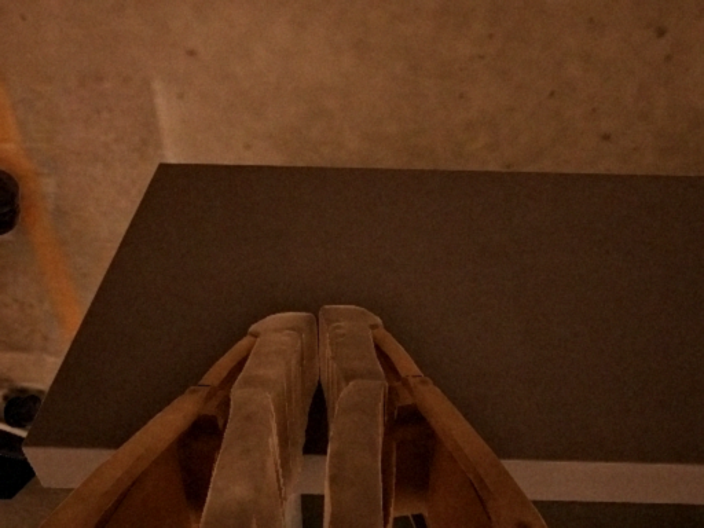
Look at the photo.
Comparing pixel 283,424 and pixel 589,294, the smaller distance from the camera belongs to pixel 283,424.
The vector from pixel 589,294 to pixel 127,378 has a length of 14.9 centimeters.
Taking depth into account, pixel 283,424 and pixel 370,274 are 8.4 centimeters apart.
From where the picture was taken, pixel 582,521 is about 40.2 centimeters away.
